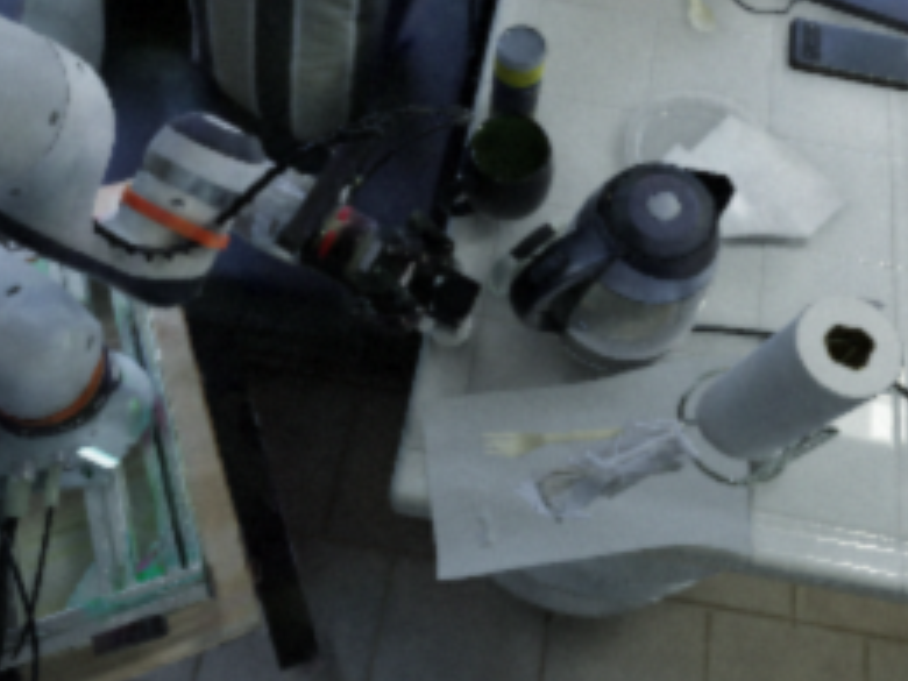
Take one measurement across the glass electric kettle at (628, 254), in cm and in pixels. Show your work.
Physical span: about 15.3 cm
Edges: (578, 209), (698, 317)
Apparent span = sqrt((698 - 578)^2 + (317 - 209)^2) = 161 px
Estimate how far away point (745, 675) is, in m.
1.74
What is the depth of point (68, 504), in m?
1.09
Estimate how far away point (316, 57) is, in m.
1.49
